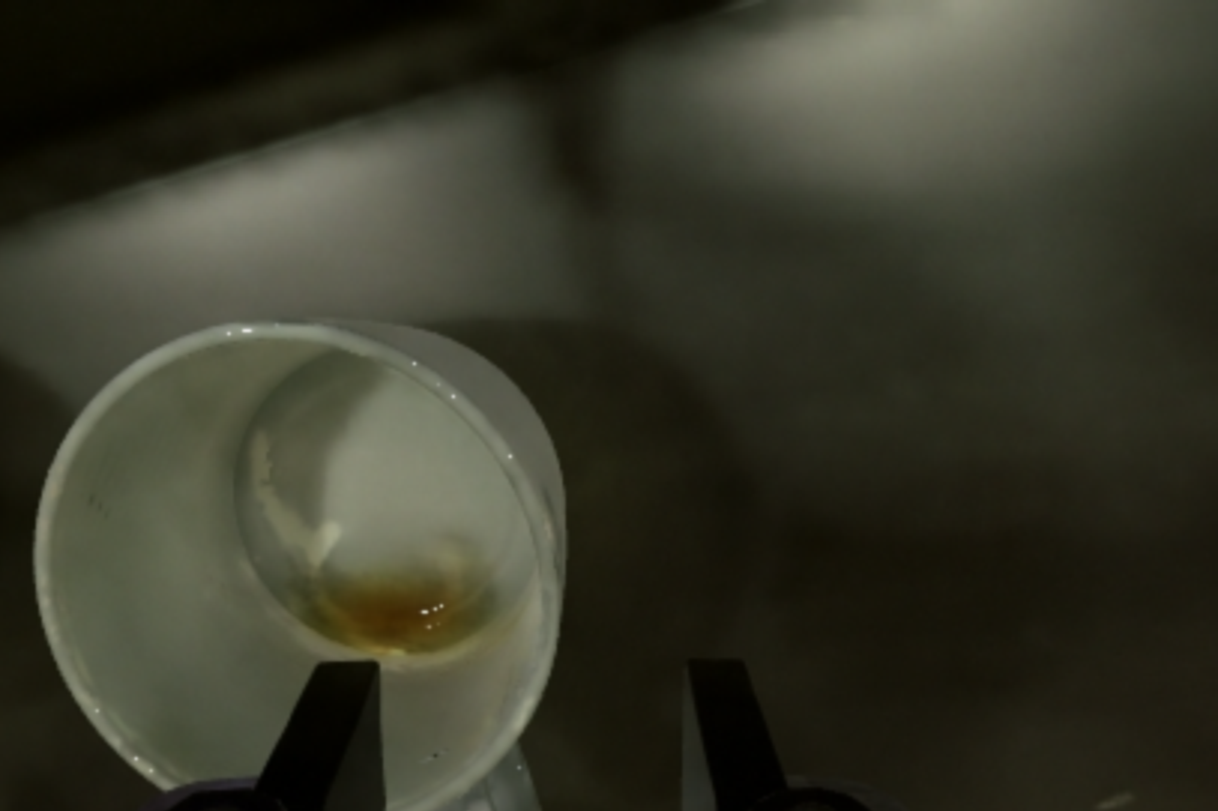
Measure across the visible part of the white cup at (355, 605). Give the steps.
Real size ~ 9.0 cm
Edge pixels: (36, 585), (559, 618)
Apparent size = sqrt((559 - 36)**2 + (618 - 585)**2) = 524 px
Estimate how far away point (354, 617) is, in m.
0.271
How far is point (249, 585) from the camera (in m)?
0.267
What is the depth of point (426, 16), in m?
0.239
